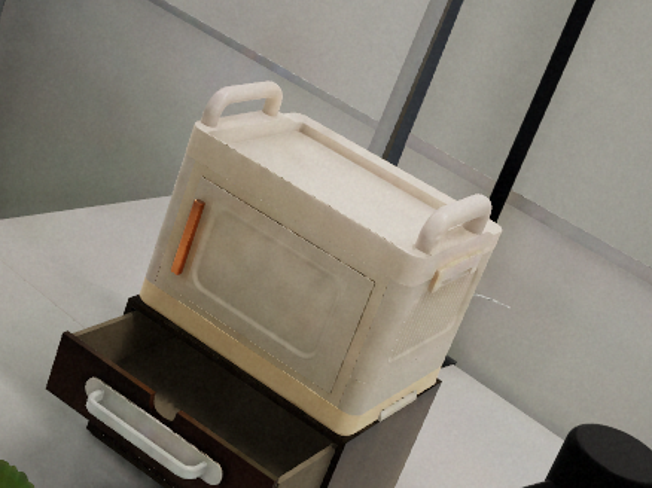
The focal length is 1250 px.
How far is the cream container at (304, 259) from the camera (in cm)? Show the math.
Real size: about 40.2 cm
Edges: (174, 187), (453, 337)
Size in pixels = sqrt((453 - 174)^2 + (337 - 187)^2) = 317 px
Depth = focal length * real size / size in pixels = 1250 * 40.2 / 317 = 158.5 cm
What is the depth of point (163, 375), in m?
1.615
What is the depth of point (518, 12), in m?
2.111
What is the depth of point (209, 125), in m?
1.516
